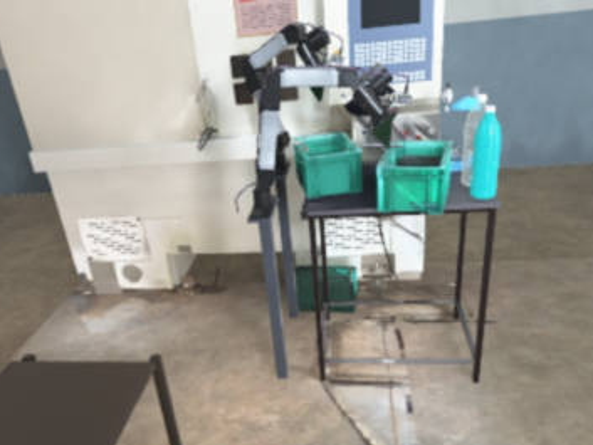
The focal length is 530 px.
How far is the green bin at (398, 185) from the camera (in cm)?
170.9
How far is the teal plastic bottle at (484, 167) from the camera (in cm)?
166.3
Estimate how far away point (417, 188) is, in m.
1.659
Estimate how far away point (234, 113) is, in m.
2.385
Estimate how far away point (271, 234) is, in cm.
189.2
